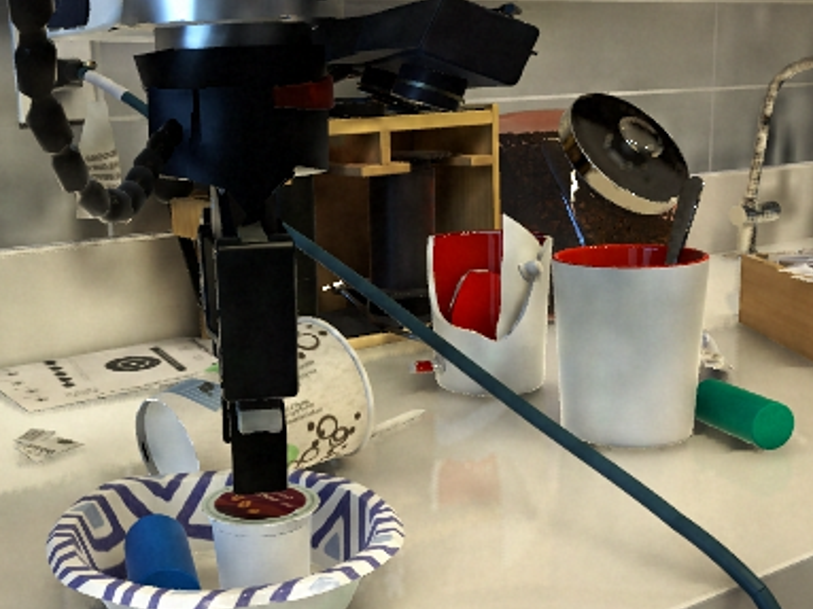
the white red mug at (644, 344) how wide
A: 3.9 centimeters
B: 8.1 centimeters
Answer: B: 8.1 centimeters
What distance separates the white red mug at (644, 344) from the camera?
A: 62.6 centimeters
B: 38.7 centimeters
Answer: A: 62.6 centimeters
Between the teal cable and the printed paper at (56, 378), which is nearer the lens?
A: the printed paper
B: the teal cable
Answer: B: the teal cable
